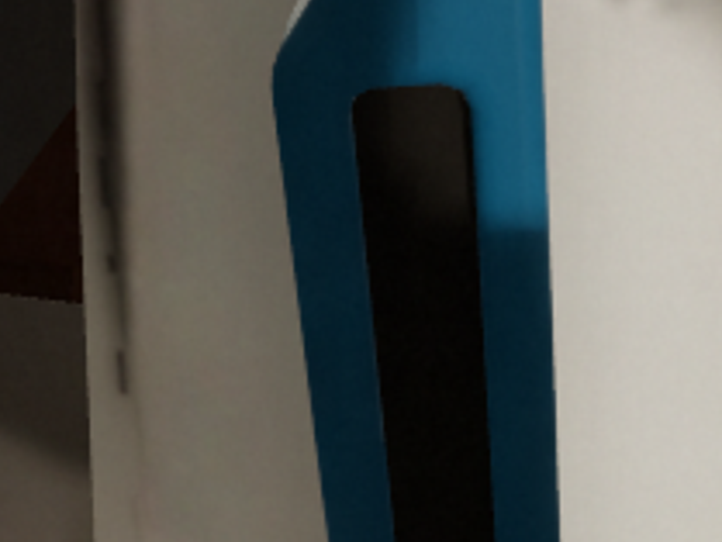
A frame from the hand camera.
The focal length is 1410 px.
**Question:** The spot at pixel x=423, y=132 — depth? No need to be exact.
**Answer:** It's about 11 centimetres away.

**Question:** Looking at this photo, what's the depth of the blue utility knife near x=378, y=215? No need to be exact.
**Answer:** I'd estimate 11 centimetres.

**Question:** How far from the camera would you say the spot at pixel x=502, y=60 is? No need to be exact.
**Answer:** Close to 10 centimetres.

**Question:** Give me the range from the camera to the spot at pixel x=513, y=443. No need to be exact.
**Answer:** Around 12 centimetres.

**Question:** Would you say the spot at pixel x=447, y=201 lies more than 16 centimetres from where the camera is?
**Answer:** No.

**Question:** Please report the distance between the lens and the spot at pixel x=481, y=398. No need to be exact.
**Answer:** Depth: 12 centimetres.

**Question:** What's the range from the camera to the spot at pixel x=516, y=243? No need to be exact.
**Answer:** Roughly 11 centimetres.

